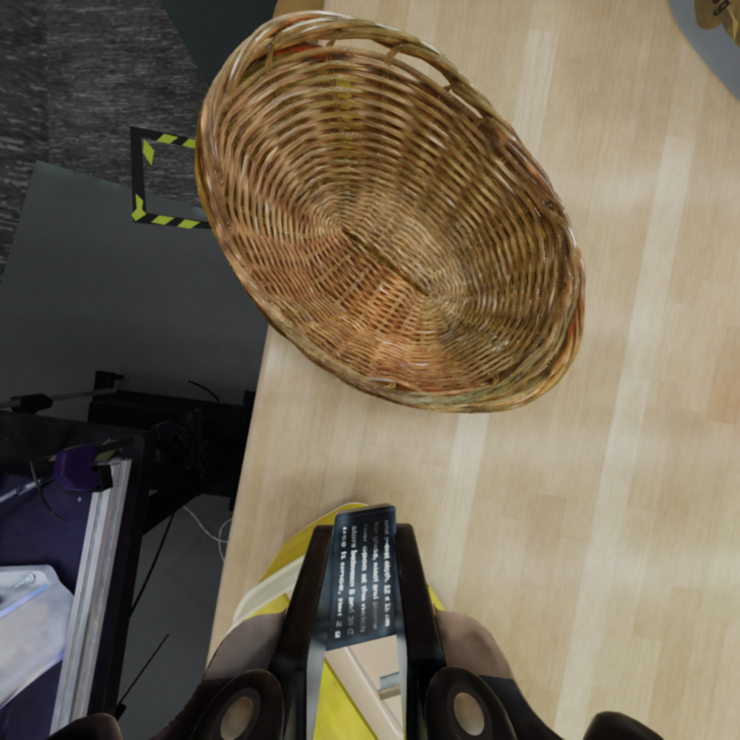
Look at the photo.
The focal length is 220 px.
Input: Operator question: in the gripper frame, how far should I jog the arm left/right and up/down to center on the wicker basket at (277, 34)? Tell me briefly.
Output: The gripper should go 0.045 metres left and 0.235 metres up.
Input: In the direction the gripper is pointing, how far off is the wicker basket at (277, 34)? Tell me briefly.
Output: 0.029 metres from the fingertips.
